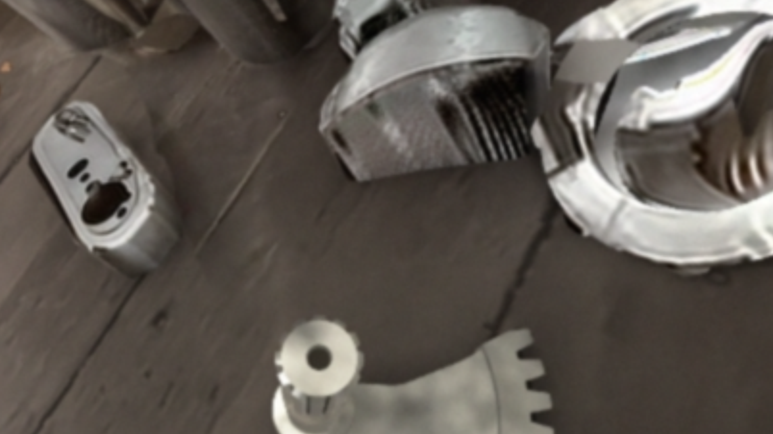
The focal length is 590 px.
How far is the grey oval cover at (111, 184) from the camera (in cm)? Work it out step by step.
Real span ≈ 5.2 cm
Endpoints: (63, 222), (143, 161)
Apparent span = √((143 − 63)² + (222 − 161)²) = 101 px
Depth = focal length × real span / apparent span = 590 × 5.2 / 101 = 30.4 cm
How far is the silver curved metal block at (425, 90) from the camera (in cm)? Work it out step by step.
Real span ≈ 9.1 cm
Endpoints: (323, 105), (549, 72)
Apparent span = √((549 − 323)² + (105 − 72)²) = 228 px
Depth = focal length × real span / apparent span = 590 × 9.1 / 228 = 23.5 cm
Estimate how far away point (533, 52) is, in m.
0.207
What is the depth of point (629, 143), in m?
0.217
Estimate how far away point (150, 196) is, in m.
0.289
